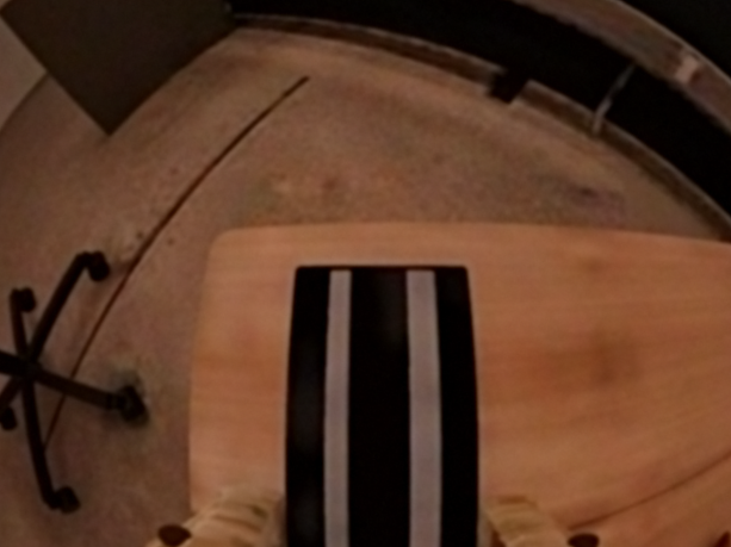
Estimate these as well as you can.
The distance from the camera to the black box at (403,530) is 7cm.
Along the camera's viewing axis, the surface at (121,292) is 65cm out.
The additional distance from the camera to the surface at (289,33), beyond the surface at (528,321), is 94cm.
